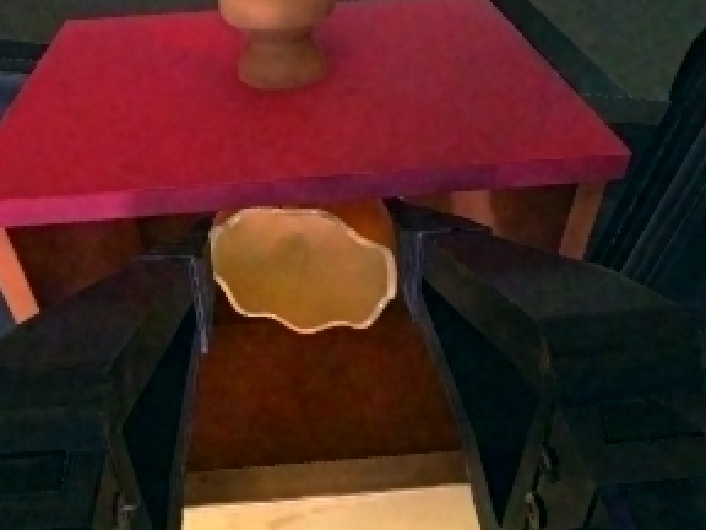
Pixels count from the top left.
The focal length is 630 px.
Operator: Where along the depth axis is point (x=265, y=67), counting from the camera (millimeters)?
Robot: 126 mm
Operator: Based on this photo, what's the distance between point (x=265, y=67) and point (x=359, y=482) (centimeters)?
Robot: 9.7 cm
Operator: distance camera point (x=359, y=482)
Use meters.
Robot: 0.151 m
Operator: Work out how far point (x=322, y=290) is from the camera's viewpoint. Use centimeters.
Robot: 16.1 cm
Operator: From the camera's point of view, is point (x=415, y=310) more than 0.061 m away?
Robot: yes
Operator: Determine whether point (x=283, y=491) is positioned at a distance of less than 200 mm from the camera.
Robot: yes
